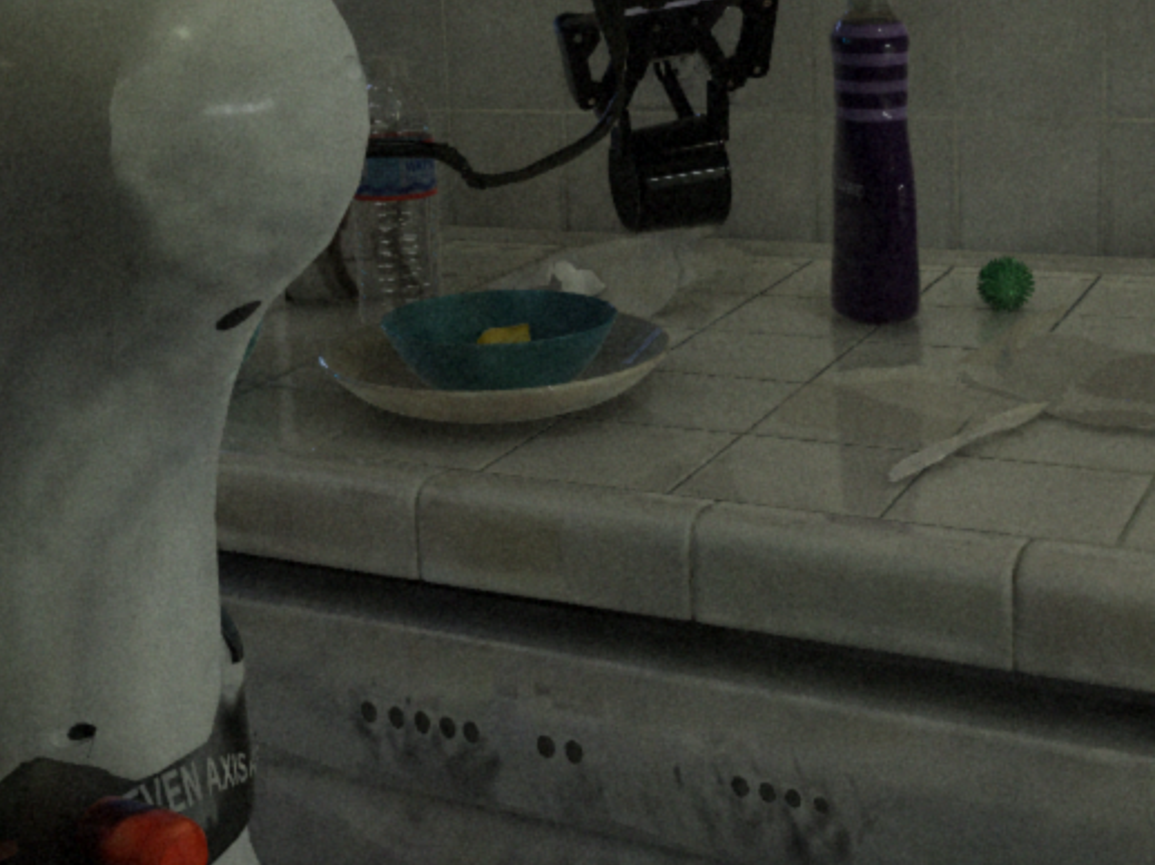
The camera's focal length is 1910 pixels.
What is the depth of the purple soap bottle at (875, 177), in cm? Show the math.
Physical span ≈ 21.3 cm
Edge pixels: (875, 11), (875, 324)
Span in pixels = 324 - 11 = 313 px
Distance = focal length · physical span / span in pixels = 1910 · 21.3 / 313 = 130.0 cm
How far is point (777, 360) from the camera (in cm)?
123.9
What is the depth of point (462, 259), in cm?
161.7
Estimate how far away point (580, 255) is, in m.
1.436
